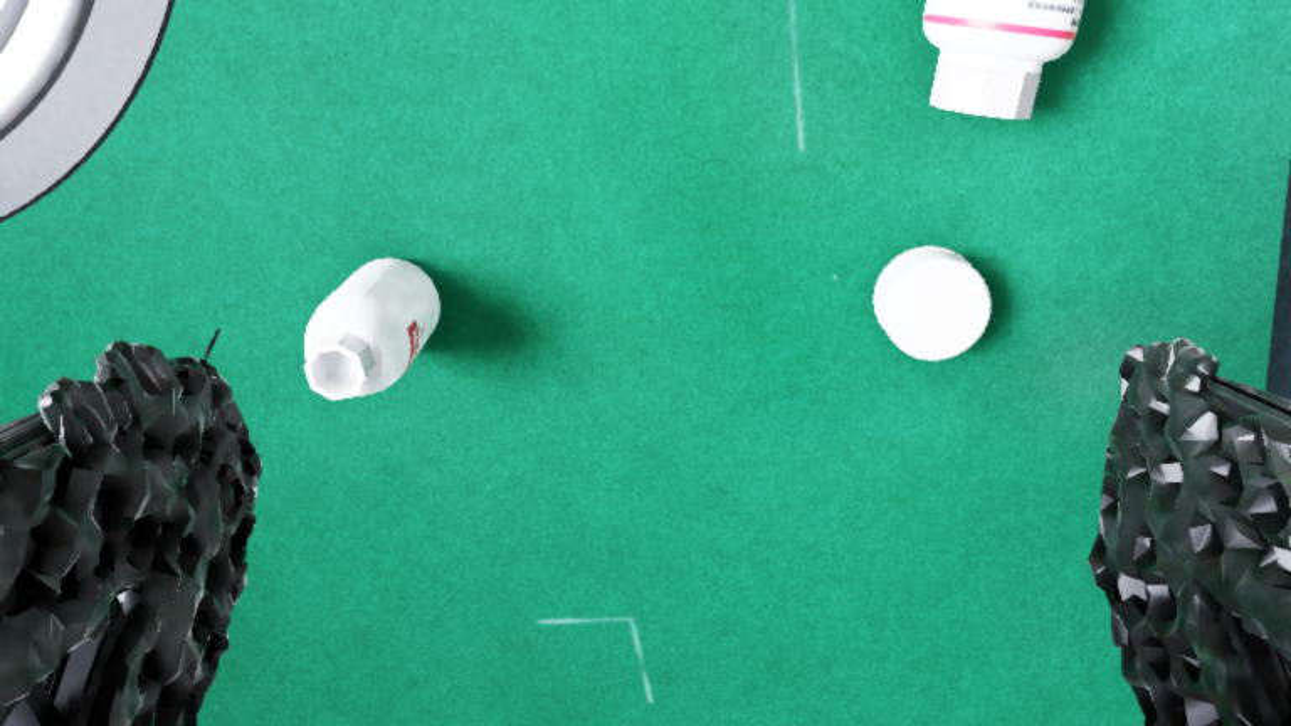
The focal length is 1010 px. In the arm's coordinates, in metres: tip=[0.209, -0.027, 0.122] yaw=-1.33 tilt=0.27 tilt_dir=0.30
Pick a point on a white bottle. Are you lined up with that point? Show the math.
White bottle: pixel (348, 357)
Spot straight below the gripper: (666, 118)
Gap right in the image ≈ -0.077 m
Gap up in the image ≈ -0.051 m
Image right, in the arm's axes = (cos(yaw), sin(yaw)) = (cos(-1.33), sin(-1.33)) = (0.238, -0.971)
Image up, in the arm's axes = (-sin(yaw), cos(yaw)) = (0.971, 0.238)
Move = gap right × image right + gap up × image up = -0.077 × (0.238, -0.971) + (-0.051) × (0.971, 0.238) = (-0.068, 0.063) m
Goal = tip + move = (0.209, -0.027) + (-0.068, 0.063) = (0.141, 0.036) m
Distance to move = √((-0.068)² + 0.063²) = 0.093 m
Lined up (within 0.02 m)? 0.093 ≥ 0.02, so no
